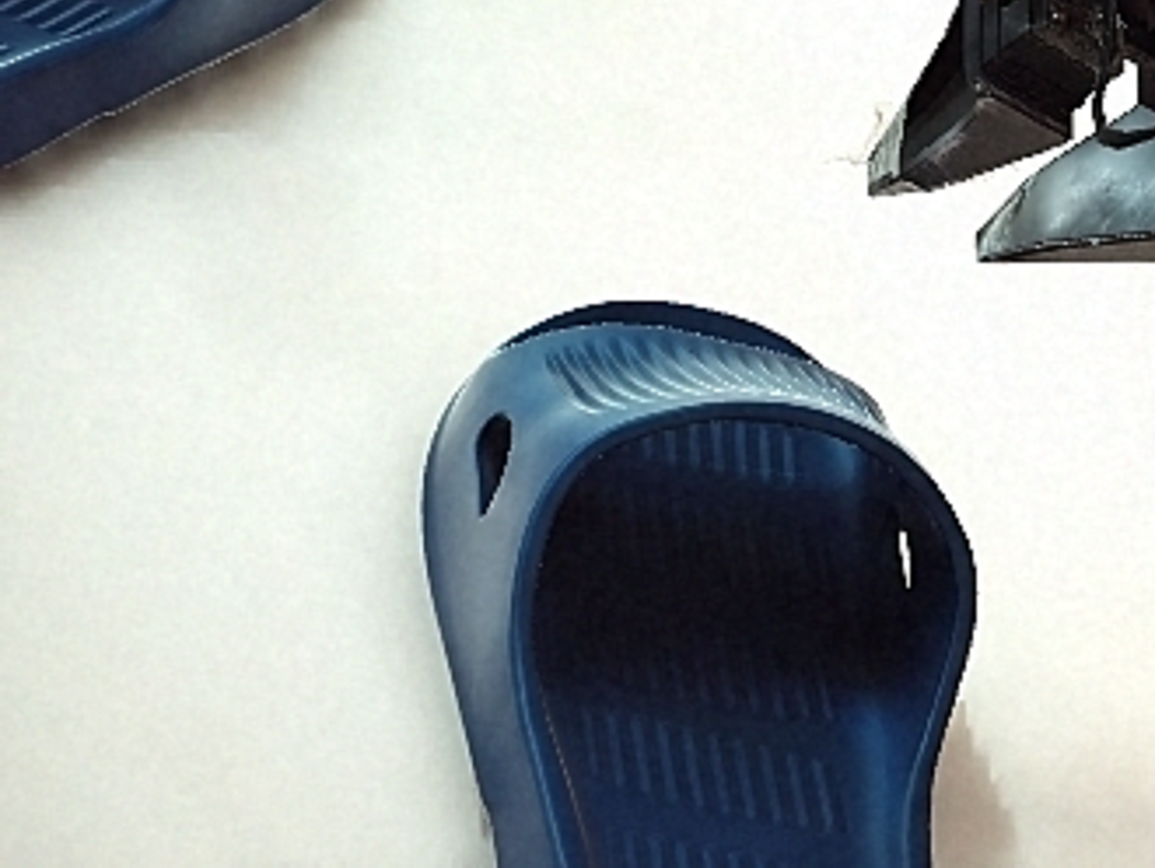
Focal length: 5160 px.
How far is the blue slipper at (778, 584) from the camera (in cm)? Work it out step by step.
Physical span ~ 12.4 cm
Edge pixels: (427, 584), (976, 584)
Apparent span = 976 - 427 = 549 px
Depth = focal length * physical span / apparent span = 5160 * 12.4 / 549 = 116.5 cm
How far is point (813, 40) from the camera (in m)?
1.49
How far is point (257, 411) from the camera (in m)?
1.21
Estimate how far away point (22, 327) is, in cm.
120.4
